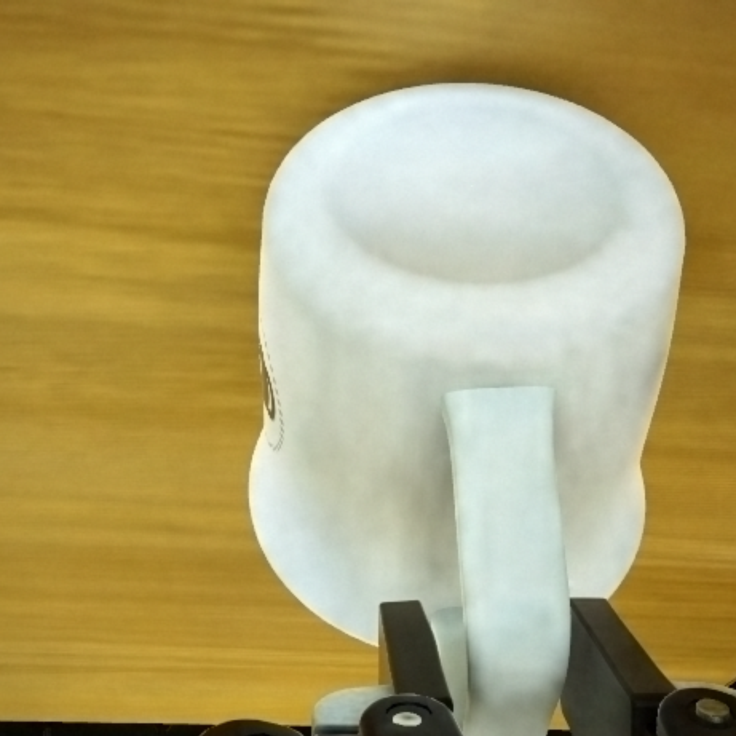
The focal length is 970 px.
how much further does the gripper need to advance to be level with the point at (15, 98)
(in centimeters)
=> About 5.6 cm
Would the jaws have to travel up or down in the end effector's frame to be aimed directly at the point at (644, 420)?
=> Up
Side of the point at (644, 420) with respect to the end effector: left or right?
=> Right
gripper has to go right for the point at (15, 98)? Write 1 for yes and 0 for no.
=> 0
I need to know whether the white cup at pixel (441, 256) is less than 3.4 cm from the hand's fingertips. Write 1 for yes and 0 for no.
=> 0
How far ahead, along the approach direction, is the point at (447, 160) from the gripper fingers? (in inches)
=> About 1.0 in
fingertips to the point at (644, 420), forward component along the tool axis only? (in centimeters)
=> About 2.0 cm
